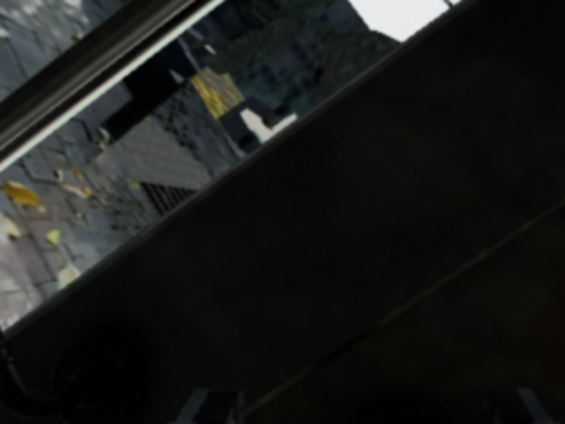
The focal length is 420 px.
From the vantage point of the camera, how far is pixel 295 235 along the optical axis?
27.2 cm

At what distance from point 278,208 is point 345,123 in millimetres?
69

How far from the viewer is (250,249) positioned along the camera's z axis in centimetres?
28.3

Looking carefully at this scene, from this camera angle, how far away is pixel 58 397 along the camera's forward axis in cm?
27.8

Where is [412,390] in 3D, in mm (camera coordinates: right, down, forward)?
(78, 103, 244)

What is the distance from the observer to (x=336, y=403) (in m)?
0.260

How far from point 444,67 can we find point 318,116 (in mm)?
85

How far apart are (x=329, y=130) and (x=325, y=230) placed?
6.3 cm

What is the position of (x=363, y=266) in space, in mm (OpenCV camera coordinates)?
(52, 32, 257)

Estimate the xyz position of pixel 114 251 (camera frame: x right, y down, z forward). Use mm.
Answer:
(-111, 25, 325)

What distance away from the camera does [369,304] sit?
0.255m

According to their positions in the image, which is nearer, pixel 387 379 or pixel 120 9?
pixel 387 379

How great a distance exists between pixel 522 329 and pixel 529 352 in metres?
0.013

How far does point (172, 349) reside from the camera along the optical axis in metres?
0.299

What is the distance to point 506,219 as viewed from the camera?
228 mm

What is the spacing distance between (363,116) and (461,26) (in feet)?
0.270

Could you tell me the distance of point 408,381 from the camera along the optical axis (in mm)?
245

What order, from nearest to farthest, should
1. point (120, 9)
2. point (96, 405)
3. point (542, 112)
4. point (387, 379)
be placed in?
point (542, 112), point (387, 379), point (96, 405), point (120, 9)

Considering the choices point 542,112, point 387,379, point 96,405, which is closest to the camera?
point 542,112

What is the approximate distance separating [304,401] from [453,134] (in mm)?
185

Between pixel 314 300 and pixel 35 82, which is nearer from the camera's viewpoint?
pixel 314 300

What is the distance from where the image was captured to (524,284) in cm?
22.3

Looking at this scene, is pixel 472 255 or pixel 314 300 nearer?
pixel 472 255
